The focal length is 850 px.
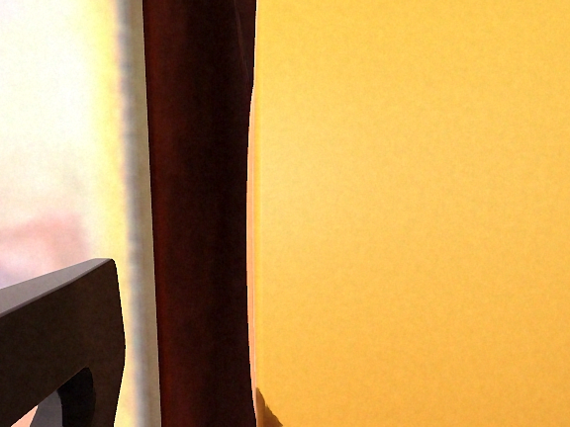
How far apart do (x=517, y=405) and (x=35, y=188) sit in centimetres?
8.2

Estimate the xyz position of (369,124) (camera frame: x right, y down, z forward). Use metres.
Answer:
(0.012, -0.013, 0.119)

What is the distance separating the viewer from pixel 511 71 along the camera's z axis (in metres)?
0.121

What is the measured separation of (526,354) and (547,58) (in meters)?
0.043

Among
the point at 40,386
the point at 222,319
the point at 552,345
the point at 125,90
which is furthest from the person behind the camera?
the point at 222,319

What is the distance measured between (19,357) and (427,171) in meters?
0.064

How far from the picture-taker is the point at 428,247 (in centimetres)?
11.6

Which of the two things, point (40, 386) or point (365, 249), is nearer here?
point (40, 386)

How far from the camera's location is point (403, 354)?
4.59 inches

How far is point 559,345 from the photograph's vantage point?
11.6 cm

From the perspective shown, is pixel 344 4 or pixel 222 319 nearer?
pixel 344 4

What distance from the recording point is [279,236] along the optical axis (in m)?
0.116

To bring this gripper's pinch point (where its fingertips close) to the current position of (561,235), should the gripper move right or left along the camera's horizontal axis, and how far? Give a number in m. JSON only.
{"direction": "right", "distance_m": 0.019}

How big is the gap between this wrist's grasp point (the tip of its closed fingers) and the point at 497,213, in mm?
19

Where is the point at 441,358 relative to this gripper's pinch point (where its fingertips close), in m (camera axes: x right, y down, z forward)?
(0.002, 0.009, 0.012)

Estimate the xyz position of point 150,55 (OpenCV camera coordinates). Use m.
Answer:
(-0.022, -0.026, 0.140)

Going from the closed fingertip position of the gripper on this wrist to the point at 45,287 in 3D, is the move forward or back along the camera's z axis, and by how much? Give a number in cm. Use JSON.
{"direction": "back", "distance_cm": 2.3}

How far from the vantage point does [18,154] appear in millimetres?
138

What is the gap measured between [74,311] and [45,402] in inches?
0.54

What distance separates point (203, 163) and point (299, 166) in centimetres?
8.6

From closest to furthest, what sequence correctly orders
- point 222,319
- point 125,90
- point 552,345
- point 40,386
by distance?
point 40,386 < point 552,345 < point 125,90 < point 222,319

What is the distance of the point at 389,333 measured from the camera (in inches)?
4.58

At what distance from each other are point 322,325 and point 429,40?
0.045m

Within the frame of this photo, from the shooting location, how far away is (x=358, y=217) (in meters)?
0.116

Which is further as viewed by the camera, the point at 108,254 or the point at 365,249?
the point at 108,254

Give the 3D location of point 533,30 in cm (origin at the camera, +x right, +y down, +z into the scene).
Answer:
(3.7, -2.7, 12.5)

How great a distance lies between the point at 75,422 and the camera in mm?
91
